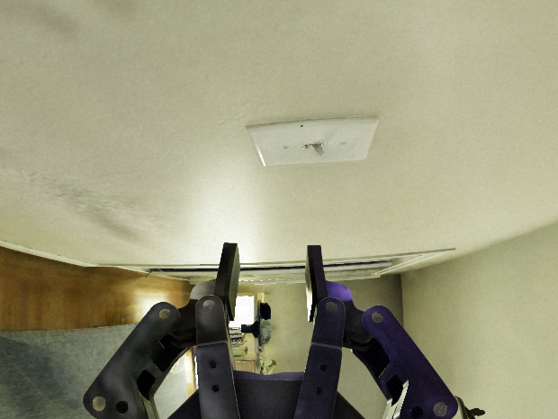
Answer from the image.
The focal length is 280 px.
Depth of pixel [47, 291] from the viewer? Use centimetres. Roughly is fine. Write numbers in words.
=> one hundred three centimetres
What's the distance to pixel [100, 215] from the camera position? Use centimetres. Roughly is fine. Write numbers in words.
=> forty-nine centimetres
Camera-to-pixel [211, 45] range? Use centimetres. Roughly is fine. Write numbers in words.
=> sixteen centimetres
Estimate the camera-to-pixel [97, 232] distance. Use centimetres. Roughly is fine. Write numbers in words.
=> sixty-three centimetres
